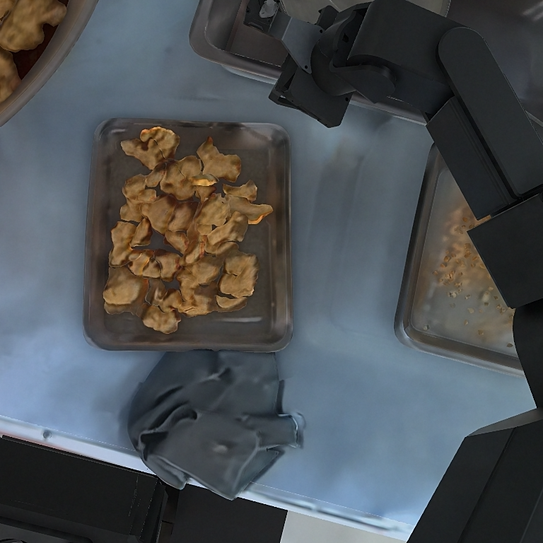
distance from the surface at column 269, row 319 to the surface at column 500, row 115, in m? Answer: about 0.385 m
I'd like to know the distance between the surface at column 180, row 508 and the dark grey cloth at column 180, row 426. Use m. Answer: about 0.675 m
So how far away from us is the dark grey cloth at column 180, row 426 in this picture, in m? Answer: about 0.748 m
Checking: how far is the surface at column 208, row 407 from the surface at column 510, row 348, in m? Answer: about 0.394 m
Of the surface at column 269, row 319 and the surface at column 327, row 118, which lies nearer to the camera? Answer: the surface at column 327, row 118
What's the camera depth reading for the surface at column 474, row 537, in m? Answer: about 0.373 m
